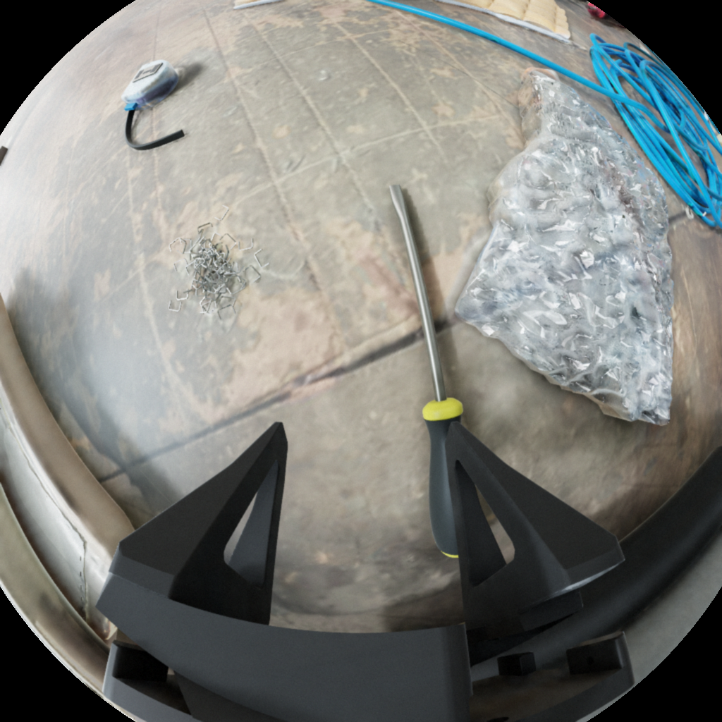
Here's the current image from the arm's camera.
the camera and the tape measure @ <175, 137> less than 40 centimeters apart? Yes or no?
Yes.

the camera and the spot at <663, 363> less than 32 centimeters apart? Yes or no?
Yes.

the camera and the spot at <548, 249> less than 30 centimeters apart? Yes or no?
Yes.

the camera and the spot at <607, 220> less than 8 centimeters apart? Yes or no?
No.

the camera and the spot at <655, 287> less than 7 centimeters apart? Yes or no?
No.

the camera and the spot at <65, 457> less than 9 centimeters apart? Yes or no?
No.

